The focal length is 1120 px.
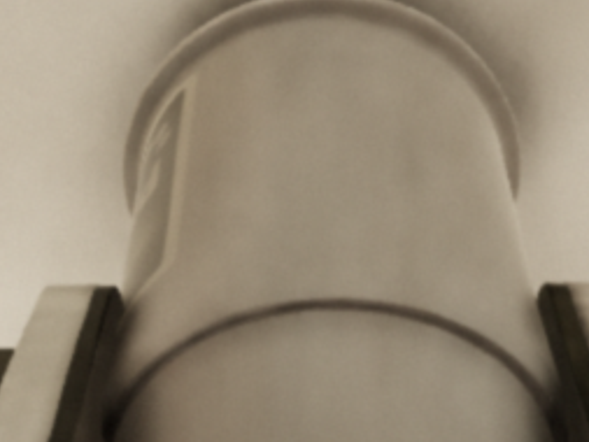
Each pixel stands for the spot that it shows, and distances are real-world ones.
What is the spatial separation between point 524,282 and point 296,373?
28mm

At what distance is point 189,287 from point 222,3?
0.183 feet

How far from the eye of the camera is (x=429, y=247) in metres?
0.086

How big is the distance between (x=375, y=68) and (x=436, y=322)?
0.037m

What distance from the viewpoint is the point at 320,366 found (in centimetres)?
7.6

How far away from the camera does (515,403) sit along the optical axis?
81 mm

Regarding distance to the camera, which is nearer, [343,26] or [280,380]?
[280,380]

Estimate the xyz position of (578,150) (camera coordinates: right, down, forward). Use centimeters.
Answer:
(3.5, -0.9, 14.0)

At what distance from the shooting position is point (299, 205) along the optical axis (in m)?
0.089

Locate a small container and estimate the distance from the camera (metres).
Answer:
[364, 157], 0.095 metres

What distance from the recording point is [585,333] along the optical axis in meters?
0.088

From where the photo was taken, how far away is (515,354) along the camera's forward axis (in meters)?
0.082

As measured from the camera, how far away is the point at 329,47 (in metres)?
0.112

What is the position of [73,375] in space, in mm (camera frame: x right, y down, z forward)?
(-16, 11, 82)

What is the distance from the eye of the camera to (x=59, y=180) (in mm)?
144

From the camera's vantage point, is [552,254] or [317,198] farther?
[552,254]

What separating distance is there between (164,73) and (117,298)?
0.036 metres
